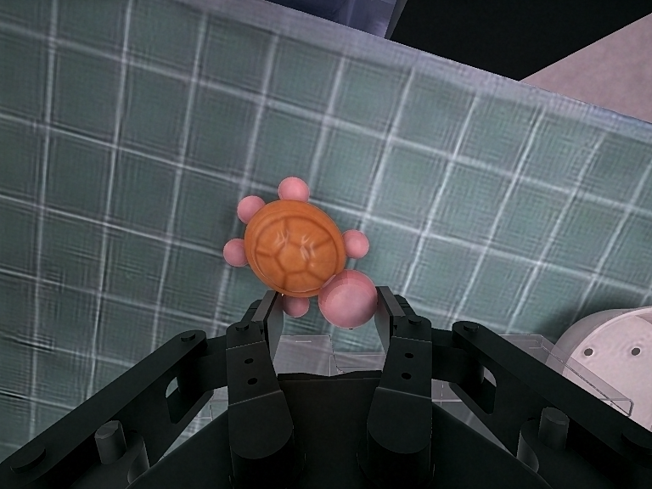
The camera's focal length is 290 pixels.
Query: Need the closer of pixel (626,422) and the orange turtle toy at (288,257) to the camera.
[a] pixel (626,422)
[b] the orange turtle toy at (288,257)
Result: a
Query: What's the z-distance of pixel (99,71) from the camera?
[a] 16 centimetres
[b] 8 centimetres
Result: a
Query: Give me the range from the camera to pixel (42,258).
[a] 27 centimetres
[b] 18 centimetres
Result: b
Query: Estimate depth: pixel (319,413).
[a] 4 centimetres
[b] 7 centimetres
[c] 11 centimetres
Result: b
